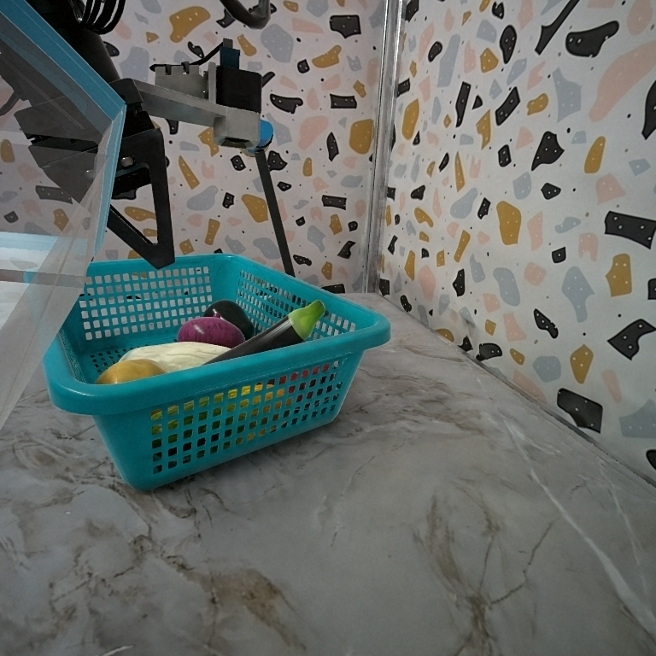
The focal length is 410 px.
Between the teal plastic basket at x=118, y=407 and the dark grey microphone stand at x=282, y=241, the more distant from the lens is the dark grey microphone stand.
In camera coordinates, the surface at x=606, y=45 has a depth of 40.3 cm.
Along the camera's viewing axis, the surface at x=397, y=342 is 60.9 cm out.
From the dark grey microphone stand at x=282, y=241 to the teal plastic basket at x=118, y=407 it is 45.2 cm.
When the surface at x=322, y=341 and the surface at x=373, y=271 are compared by camera distance, the farther is the surface at x=373, y=271.
